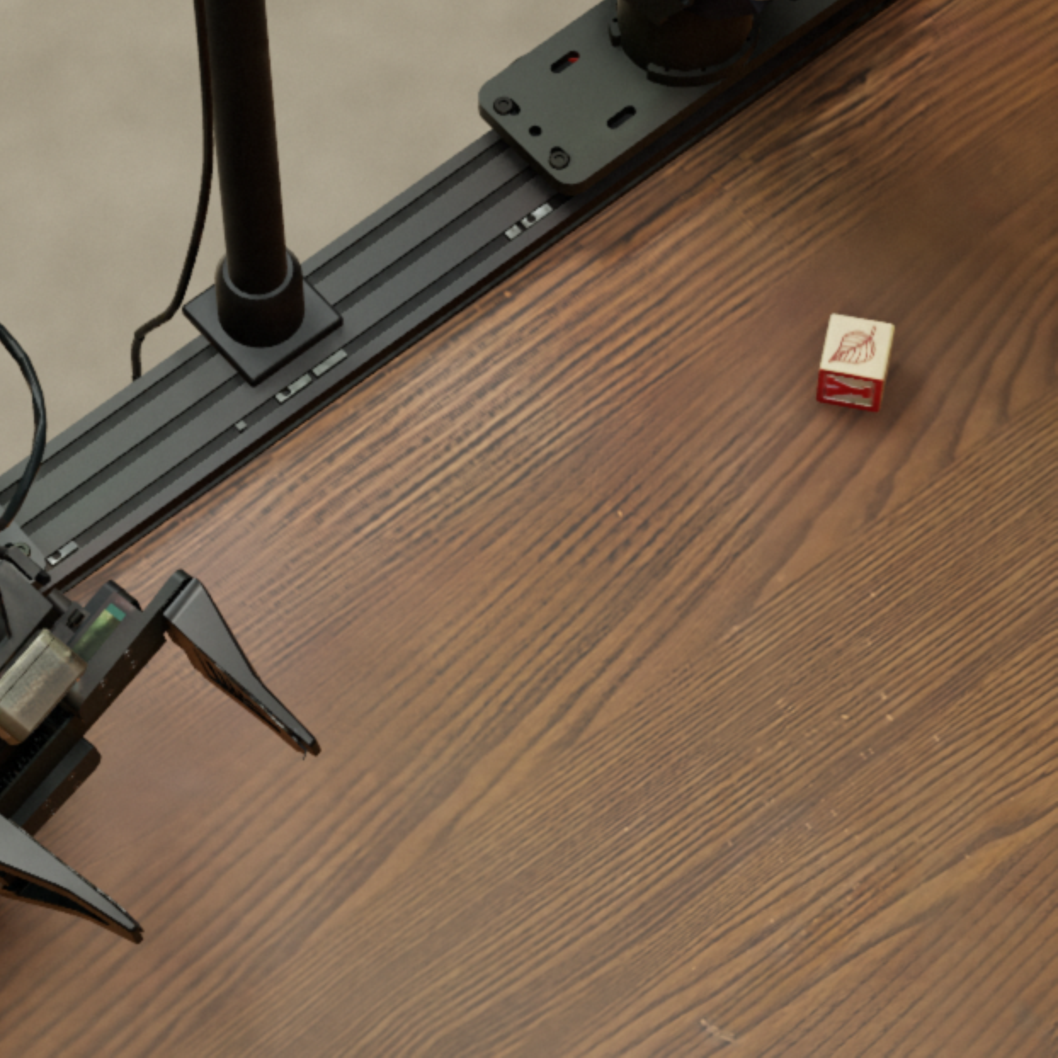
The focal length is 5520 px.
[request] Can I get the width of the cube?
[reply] ~3 cm
